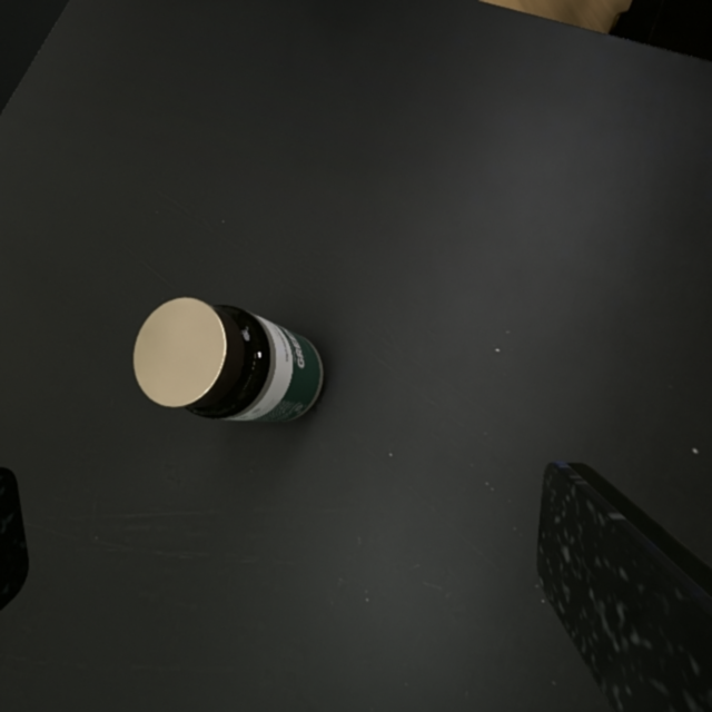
Tell me the distance from the viewpoint to the point at (655, 513). Write numbers in words.

Twenty-five centimetres.

Tell me the distance from the viewpoint to the point at (116, 22). Write numbers in words.

Forty-five centimetres.

Tell me the distance from the viewpoint to the point at (205, 394). Write numbers in words.

Twenty-one centimetres.

